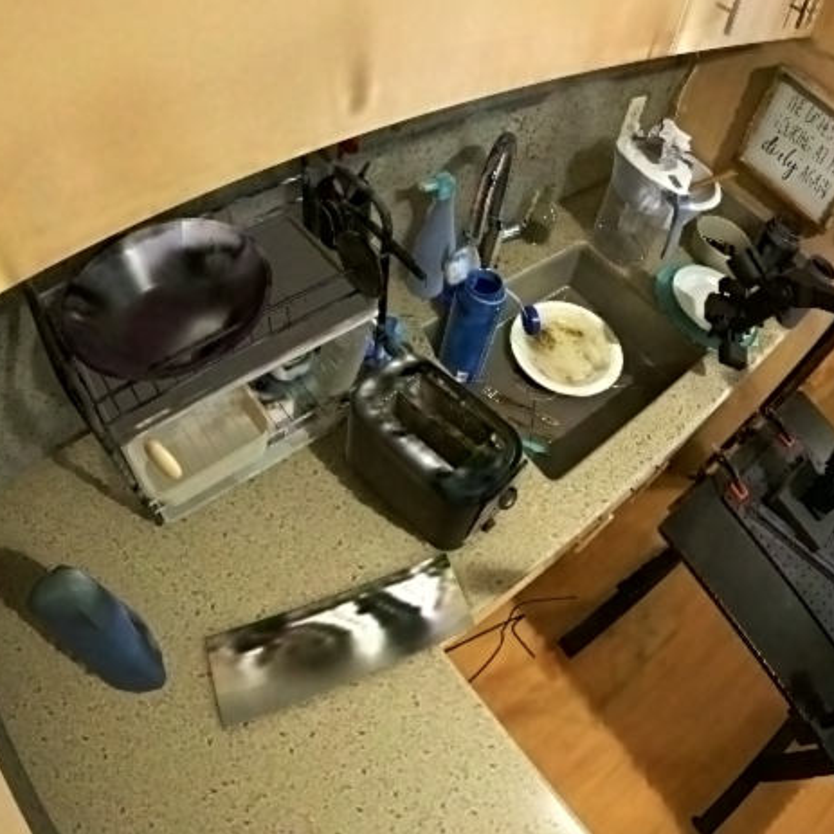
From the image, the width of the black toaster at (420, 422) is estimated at 26.9 cm.
